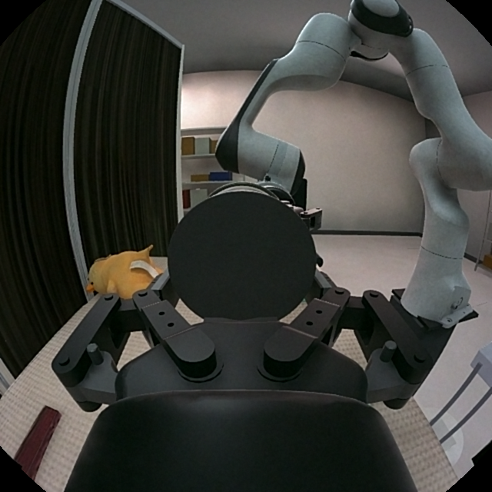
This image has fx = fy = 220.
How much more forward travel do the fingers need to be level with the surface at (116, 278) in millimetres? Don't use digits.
two hundred fifteen millimetres
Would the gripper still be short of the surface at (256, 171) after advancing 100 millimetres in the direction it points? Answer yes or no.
yes
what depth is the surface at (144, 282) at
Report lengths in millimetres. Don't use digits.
four hundred fifteen millimetres
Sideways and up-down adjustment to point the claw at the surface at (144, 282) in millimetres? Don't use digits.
two hundred four millimetres to the left, then one hundred twenty-nine millimetres down
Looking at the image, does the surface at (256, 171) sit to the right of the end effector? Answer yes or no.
yes
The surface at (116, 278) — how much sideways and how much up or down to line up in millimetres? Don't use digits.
two hundred fifty-eight millimetres to the left, then one hundred thirteen millimetres down
